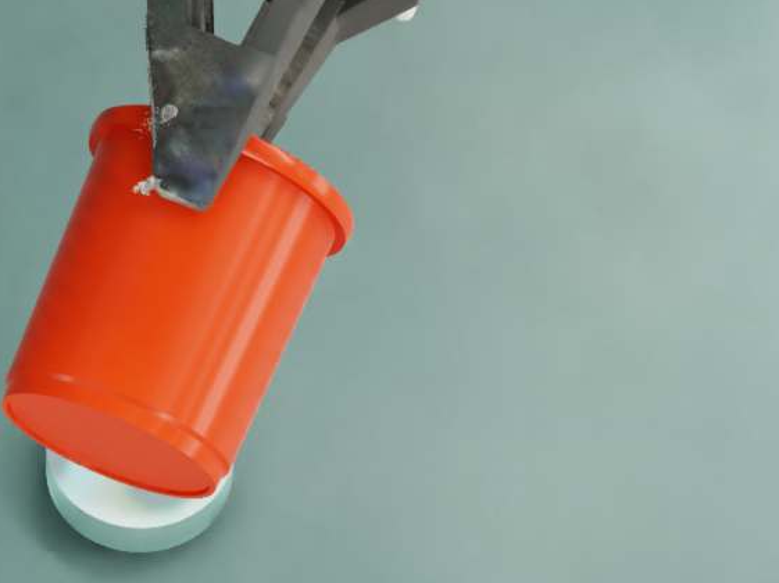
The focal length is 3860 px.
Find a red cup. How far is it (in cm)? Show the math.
Position in the image: (125, 367)
Opposite edges: (51, 263), (287, 342)
Span in pixels = sqrt((287 - 51)**2 + (342 - 263)**2) = 249 px
Actual span ~ 5.4 cm
Depth = focal length * actual span / span in pixels = 3860 * 5.4 / 249 = 83.7 cm
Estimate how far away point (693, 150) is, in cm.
114.4
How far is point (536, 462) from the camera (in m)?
1.085
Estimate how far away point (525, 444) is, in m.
1.088
